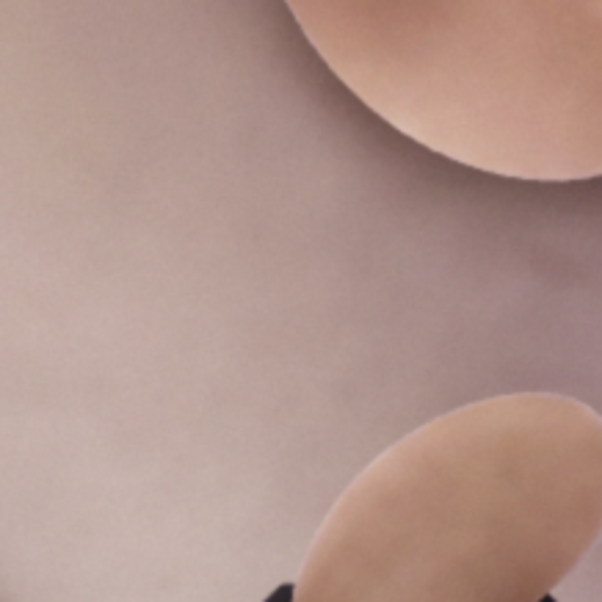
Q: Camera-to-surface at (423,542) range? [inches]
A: Maybe 3.3 inches.
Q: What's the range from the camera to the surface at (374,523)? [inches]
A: Around 3.4 inches.
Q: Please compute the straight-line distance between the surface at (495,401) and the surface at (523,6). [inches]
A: Around 2.0 inches.
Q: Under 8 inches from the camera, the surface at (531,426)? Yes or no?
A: yes
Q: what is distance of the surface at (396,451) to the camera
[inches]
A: Approximately 3.6 inches.
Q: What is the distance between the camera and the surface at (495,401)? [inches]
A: Estimated at 3.5 inches.
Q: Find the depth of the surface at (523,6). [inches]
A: Maybe 3.8 inches.
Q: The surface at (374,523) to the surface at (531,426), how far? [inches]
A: Approximately 0.9 inches.
